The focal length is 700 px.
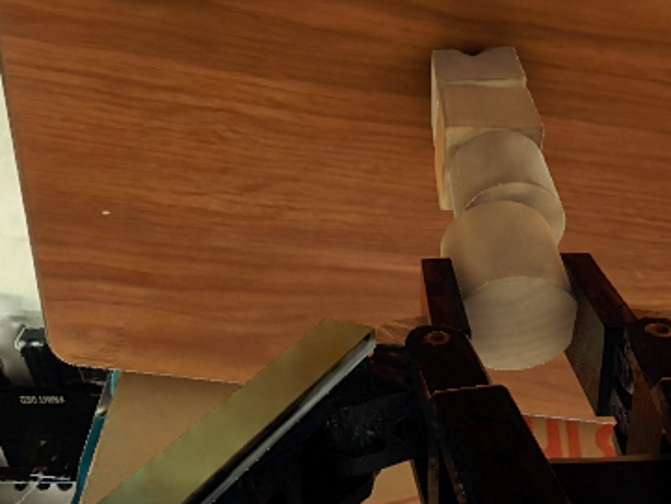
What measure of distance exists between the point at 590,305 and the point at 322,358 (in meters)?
0.060

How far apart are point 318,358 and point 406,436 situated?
2.4cm

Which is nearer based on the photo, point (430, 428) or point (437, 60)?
point (430, 428)

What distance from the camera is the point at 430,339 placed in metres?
0.125

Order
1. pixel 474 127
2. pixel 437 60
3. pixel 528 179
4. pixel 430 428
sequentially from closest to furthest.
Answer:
1. pixel 430 428
2. pixel 528 179
3. pixel 474 127
4. pixel 437 60

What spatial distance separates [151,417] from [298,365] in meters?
0.273

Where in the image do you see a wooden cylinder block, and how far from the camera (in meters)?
[493, 246], 0.155 meters

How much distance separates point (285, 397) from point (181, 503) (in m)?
0.024

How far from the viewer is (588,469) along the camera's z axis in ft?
0.315

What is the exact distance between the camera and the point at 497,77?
224 millimetres

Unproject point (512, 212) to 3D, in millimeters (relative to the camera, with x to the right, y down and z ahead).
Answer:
(42, -9, 164)

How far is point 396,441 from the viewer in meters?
0.124

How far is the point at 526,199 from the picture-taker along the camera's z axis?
17.9cm

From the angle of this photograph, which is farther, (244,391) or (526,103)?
(526,103)

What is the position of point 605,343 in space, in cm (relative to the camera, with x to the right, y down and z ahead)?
(5.2, 1.8, 13.2)

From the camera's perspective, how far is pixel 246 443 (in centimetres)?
9.6

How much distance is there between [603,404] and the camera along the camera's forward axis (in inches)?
5.42

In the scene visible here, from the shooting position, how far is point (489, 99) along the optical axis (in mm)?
216
